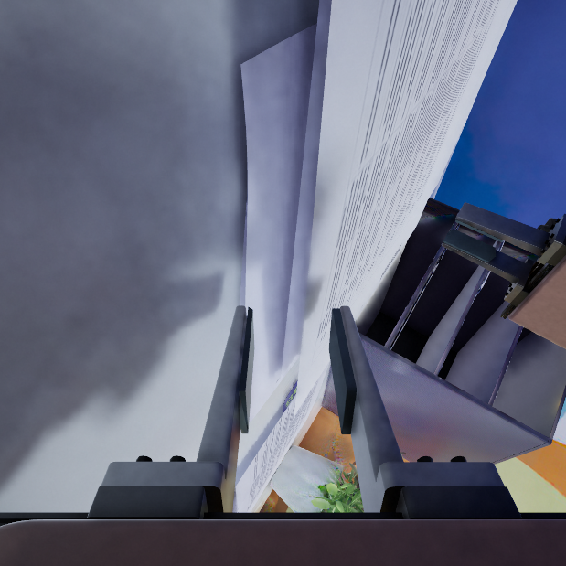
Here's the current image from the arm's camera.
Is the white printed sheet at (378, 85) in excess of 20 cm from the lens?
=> nope
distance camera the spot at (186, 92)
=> approximately 10 cm
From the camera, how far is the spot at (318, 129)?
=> approximately 16 cm
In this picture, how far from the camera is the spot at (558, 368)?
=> approximately 53 cm
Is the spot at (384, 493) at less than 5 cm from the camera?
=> nope
